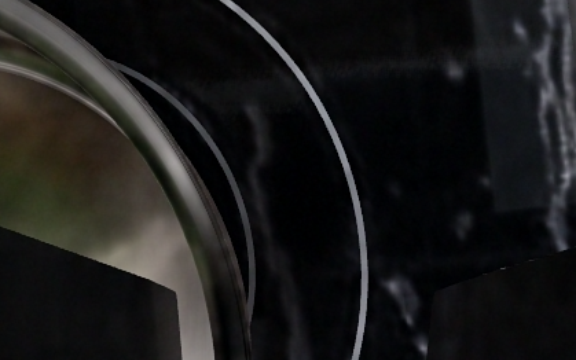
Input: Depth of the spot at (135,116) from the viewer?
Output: approximately 9.8 centimetres
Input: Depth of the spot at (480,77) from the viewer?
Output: approximately 12.1 centimetres
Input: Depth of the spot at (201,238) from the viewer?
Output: approximately 9.7 centimetres
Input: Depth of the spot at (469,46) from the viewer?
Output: approximately 12.2 centimetres
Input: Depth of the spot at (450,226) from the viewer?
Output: approximately 12.1 centimetres
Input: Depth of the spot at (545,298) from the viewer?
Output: approximately 5.9 centimetres
